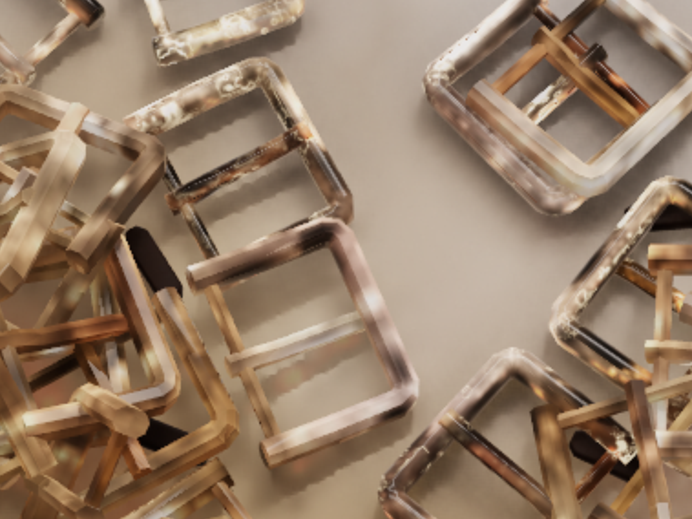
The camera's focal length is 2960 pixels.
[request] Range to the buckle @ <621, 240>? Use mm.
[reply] 323 mm
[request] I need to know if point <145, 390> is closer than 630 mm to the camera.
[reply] yes
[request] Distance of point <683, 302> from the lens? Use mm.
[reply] 319 mm
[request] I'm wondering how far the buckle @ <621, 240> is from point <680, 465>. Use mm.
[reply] 27 mm
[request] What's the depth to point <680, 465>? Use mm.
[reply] 312 mm
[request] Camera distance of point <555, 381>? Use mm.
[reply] 317 mm
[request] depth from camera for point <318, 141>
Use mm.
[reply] 330 mm
